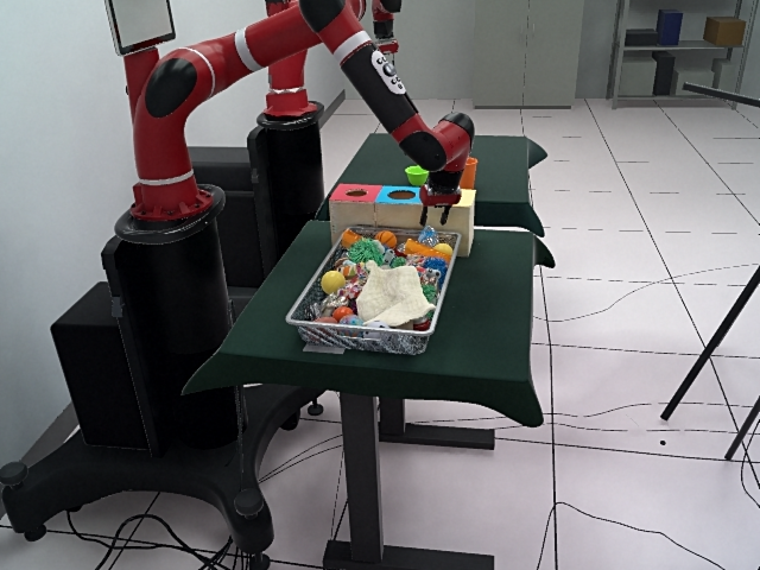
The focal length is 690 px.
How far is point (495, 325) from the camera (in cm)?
156.9
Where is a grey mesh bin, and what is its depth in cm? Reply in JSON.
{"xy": [335, 348], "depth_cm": 150.9}
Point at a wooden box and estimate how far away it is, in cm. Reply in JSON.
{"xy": [348, 201], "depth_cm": 189.0}
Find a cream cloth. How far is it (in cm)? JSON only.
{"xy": [385, 297], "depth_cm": 157.6}
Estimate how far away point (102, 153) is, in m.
2.564
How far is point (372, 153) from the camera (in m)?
2.758
